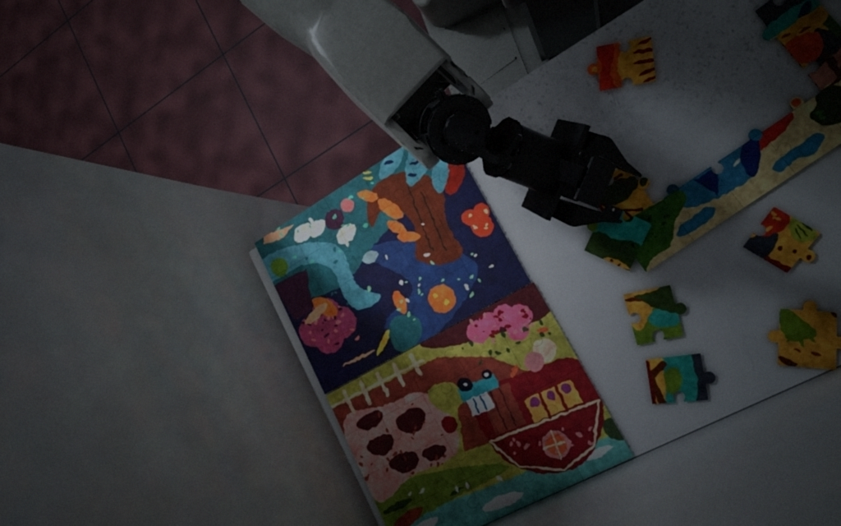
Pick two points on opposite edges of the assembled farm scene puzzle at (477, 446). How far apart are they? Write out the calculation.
Real span: about 8.1 cm
Edge pixels: (461, 416), (494, 477)
Span in pixels = sqrt((494 - 461)^2 + (477 - 416)^2) = 69 px
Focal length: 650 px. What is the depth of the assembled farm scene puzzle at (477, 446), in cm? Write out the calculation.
Depth = focal length * real span / span in pixels = 650 * 8.1 / 69 = 76.3 cm
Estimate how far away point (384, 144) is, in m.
1.64
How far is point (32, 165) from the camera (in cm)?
63.5
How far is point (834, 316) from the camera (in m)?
0.68
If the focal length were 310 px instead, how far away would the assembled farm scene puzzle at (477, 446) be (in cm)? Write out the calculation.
Depth = focal length * real span / span in pixels = 310 * 8.1 / 69 = 36.4 cm
